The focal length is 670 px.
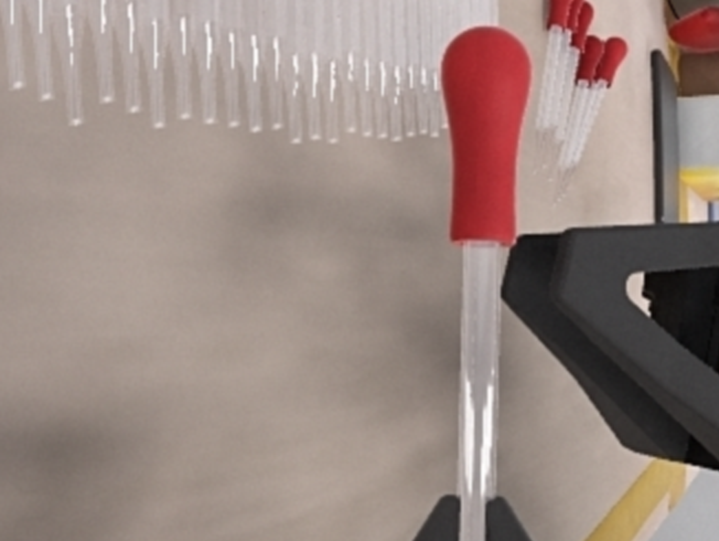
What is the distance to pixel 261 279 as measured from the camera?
17.2cm

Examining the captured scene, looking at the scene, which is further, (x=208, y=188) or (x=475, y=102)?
(x=208, y=188)

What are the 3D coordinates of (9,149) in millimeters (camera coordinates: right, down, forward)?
(-69, -24, 118)

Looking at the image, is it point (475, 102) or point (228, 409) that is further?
point (228, 409)

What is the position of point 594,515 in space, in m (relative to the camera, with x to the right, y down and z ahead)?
(0.146, 0.156, 0.384)

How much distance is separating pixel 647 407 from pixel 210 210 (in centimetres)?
11.9

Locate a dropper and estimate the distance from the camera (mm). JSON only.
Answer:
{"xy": [484, 149], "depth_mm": 101}

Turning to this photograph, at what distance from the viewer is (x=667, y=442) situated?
0.158 meters

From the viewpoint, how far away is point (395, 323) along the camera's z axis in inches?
8.62

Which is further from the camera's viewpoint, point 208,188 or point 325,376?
point 325,376

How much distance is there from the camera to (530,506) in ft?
0.997

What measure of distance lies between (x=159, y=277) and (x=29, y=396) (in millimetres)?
41

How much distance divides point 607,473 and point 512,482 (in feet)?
0.505

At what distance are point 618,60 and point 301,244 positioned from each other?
0.266 meters

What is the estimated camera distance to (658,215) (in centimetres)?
50.0

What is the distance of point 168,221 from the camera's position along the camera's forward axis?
149 millimetres

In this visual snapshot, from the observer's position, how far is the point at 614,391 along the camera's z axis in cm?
14.9

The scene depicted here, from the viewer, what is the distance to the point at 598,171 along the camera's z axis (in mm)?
391
